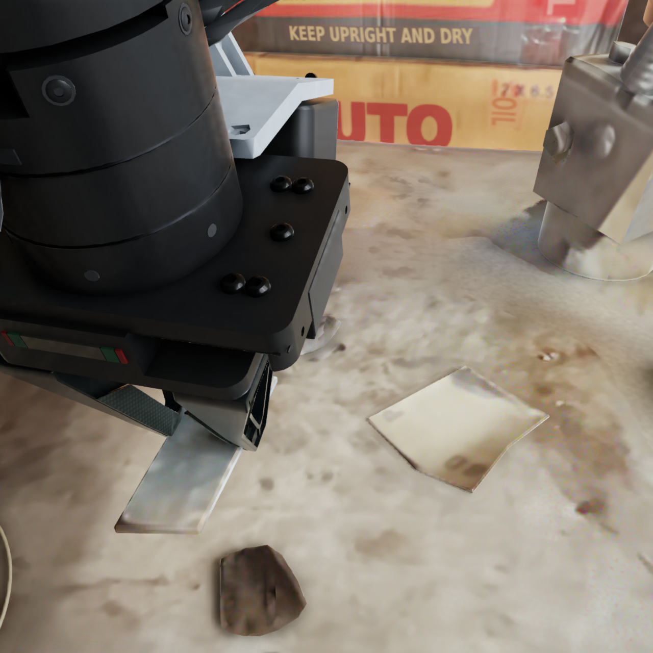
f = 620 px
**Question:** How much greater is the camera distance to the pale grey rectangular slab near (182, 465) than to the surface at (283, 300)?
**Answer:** 7.8 cm

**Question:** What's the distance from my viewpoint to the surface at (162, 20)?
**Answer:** 11.1 cm

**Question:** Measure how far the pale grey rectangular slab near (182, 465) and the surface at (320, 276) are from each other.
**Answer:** 10.1 cm

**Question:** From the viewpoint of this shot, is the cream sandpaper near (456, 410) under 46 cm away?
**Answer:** yes

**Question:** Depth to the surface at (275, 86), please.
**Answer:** 18.3 cm

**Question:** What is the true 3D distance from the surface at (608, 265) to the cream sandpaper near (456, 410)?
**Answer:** 19.1 cm

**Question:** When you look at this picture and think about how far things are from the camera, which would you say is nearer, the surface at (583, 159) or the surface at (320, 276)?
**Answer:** the surface at (320, 276)

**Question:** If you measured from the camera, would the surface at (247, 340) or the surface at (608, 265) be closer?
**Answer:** the surface at (247, 340)

